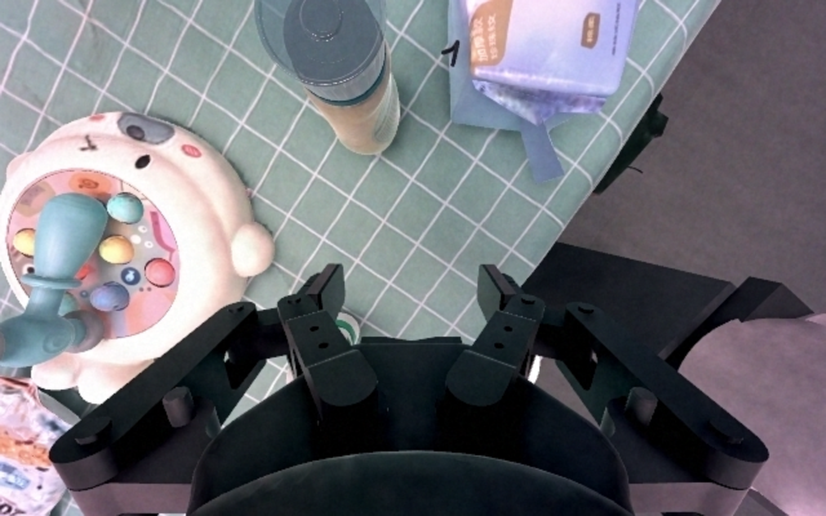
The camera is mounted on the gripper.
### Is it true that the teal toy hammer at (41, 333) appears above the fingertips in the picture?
No

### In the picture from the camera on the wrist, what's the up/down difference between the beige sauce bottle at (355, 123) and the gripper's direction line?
Up: 8.1 cm

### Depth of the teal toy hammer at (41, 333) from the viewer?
19.8 cm

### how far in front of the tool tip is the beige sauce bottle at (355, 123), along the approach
5.0 cm

